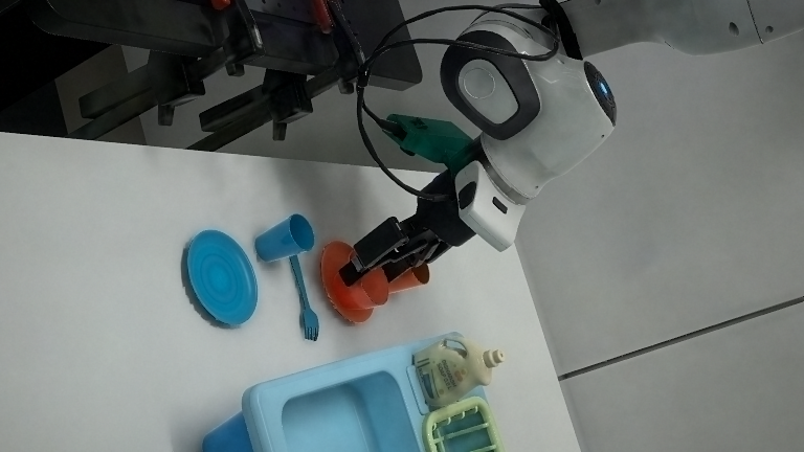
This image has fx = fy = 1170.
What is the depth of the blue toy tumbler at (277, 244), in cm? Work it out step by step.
Actual size ~ 6.3 cm
Edge pixels: (258, 254), (311, 227)
Apparent size = sqrt((311 - 258)**2 + (254 - 227)**2) = 59 px
Depth = focal length * actual size / apparent size = 1170 * 6.3 / 59 = 124.9 cm
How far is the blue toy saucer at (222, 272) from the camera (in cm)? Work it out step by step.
Actual size ~ 9.8 cm
Edge pixels: (200, 233), (244, 322)
Apparent size = sqrt((244 - 200)**2 + (322 - 233)**2) = 99 px
Depth = focal length * actual size / apparent size = 1170 * 9.8 / 99 = 115.8 cm
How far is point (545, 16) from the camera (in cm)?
122.1
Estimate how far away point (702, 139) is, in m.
1.599
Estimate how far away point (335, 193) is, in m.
1.389
